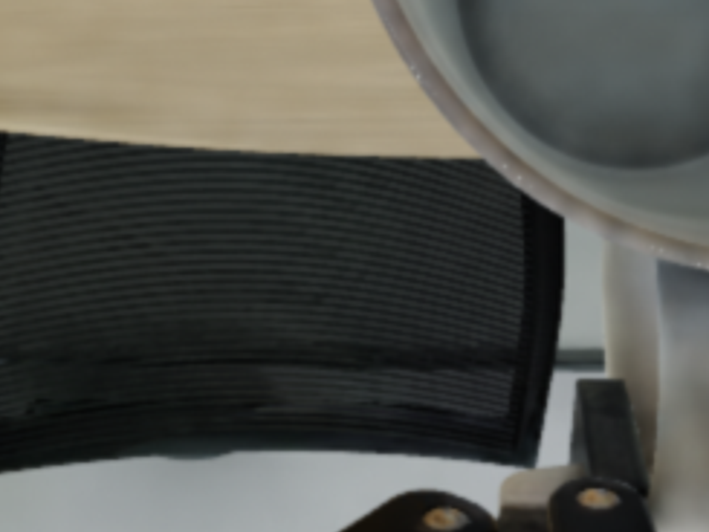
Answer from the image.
Looking through the camera, the surface at x=400, y=279 is about 82.4 cm away.
The distance from the camera to the surface at x=690, y=250 comes out to 9.9 cm.
The distance from the camera to the surface at x=322, y=70 is 44.4 cm.
The surface at x=400, y=279 lies at a distance from the surface at x=614, y=394 of about 66.9 cm.
From where the picture was taken, the surface at x=102, y=206 is about 76.5 cm away.
Of the surface at x=614, y=394 and the surface at x=672, y=374, the more distant from the viewpoint is the surface at x=614, y=394.
Measured from the camera, the surface at x=96, y=146 is 75.6 cm away.
The distance of the surface at x=672, y=374 from the surface at x=322, y=70 is about 34.4 cm.
